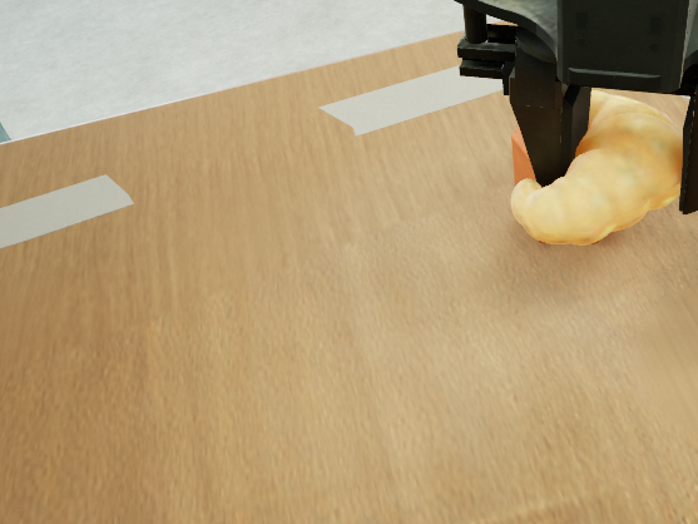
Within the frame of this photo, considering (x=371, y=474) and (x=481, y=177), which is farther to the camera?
(x=481, y=177)

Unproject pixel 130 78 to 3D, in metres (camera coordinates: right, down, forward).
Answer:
(-0.445, -0.377, 1.788)

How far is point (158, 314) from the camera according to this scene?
1.123 ft

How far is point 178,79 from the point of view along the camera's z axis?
1.751 m

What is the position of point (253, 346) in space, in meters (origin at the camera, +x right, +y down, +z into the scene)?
(-0.035, 0.032, 0.321)

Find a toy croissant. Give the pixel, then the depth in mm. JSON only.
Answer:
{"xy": [610, 182], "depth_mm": 235}

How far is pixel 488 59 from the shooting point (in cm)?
24.2

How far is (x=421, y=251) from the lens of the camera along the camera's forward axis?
338 millimetres

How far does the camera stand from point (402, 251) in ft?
1.115

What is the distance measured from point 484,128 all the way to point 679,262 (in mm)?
115

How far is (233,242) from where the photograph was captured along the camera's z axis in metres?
0.363

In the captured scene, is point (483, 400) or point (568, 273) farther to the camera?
point (568, 273)

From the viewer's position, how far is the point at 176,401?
0.310 metres

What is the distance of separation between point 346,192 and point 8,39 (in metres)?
1.862

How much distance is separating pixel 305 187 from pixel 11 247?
0.132 m

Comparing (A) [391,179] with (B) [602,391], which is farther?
(A) [391,179]

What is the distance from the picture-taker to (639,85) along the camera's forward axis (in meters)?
0.191

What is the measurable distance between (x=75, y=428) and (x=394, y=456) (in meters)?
0.117
